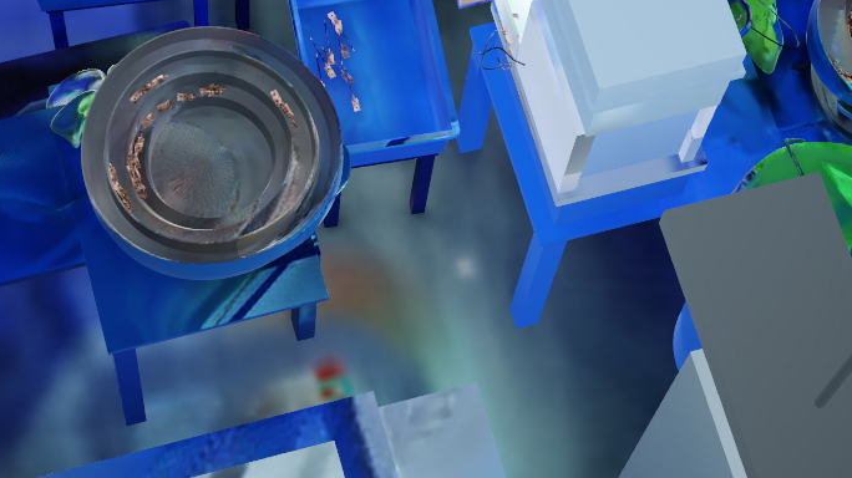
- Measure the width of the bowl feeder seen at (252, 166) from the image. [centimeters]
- about 50 cm
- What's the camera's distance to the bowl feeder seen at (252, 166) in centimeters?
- about 450 cm
